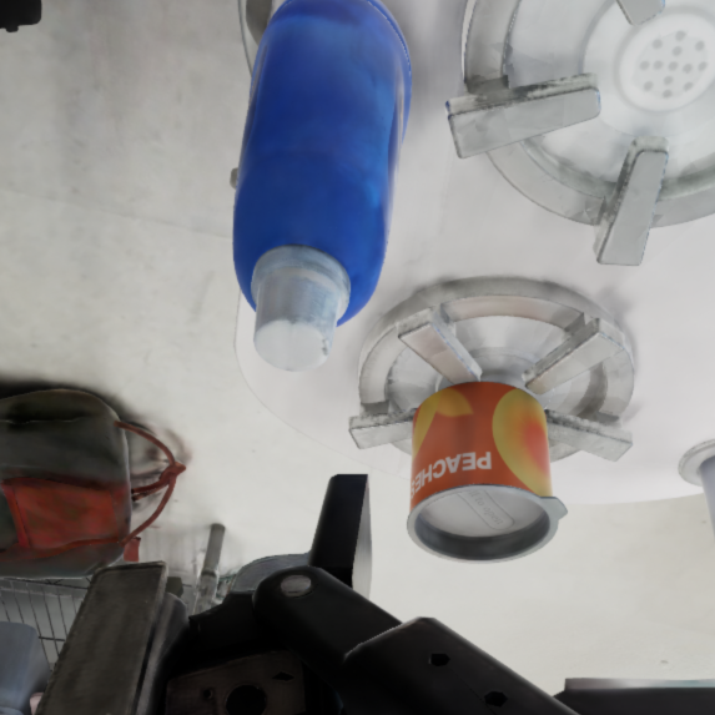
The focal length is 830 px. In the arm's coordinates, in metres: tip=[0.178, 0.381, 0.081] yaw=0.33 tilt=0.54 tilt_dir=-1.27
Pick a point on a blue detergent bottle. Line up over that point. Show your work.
Blue detergent bottle: pixel (312, 169)
Spot straight below the gripper: (534, 89)
Gap right in the image ≈ -0.061 m
Gap up in the image ≈ 0.019 m (measured in the arm's xy plane; from this camera angle, the point appears below the landing spot)
Image right, in the arm's axes = (cos(yaw), sin(yaw)) = (cos(0.33), sin(0.33)) = (0.946, 0.324)
Image up, in the arm's axes = (-sin(yaw), cos(yaw)) = (-0.324, 0.946)
Move = gap right * image right + gap up * image up = -0.061 * (0.946, 0.324) + 0.019 * (-0.324, 0.946) = (-0.064, -0.002) m
New position = tip + move = (0.178, 0.381) + (-0.064, -0.002) = (0.114, 0.379) m
Distance to move = sqrt((-0.064)^2 + (-0.002)^2) = 0.064 m
Already lined up (within 0.02 m)? 0.064 >= 0.02, so no
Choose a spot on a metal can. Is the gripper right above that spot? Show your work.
Metal can: pixel (472, 417)
Spot straight below the gripper: (534, 89)
Gap right in the image ≈ -0.015 m
Gap up in the image ≈ -0.136 m
Image right, in the arm's axes = (cos(yaw), sin(yaw)) = (cos(0.33), sin(0.33)) = (0.946, 0.324)
Image up, in the arm's axes = (-sin(yaw), cos(yaw)) = (-0.324, 0.946)
Move = gap right * image right + gap up * image up = -0.015 * (0.946, 0.324) + (-0.136) * (-0.324, 0.946) = (0.030, -0.134) m
New position = tip + move = (0.178, 0.381) + (0.030, -0.134) = (0.208, 0.247) m
Distance to move = sqrt(0.030^2 + (-0.134)^2) = 0.137 m
Lined up (within 0.02 m)? 0.137 >= 0.02, so no
